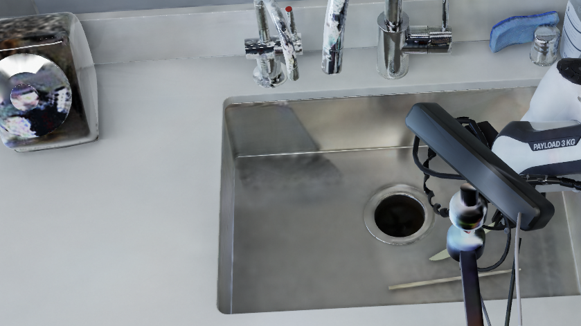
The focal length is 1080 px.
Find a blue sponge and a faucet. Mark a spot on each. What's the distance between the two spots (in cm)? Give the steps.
Blue sponge: pixel (507, 32), depth ≈ 177.4 cm
Faucet: pixel (435, 41), depth ≈ 173.9 cm
Offset in the image plane ≈ 12.3 cm
Depth offset = 177.4 − 173.9 = 3.5 cm
Total distance = √(offset in the image plane² + depth offset²) = √(12.3² + 3.5²) = 12.8 cm
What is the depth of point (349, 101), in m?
1.823
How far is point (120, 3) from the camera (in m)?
1.756
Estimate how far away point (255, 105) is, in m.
1.821
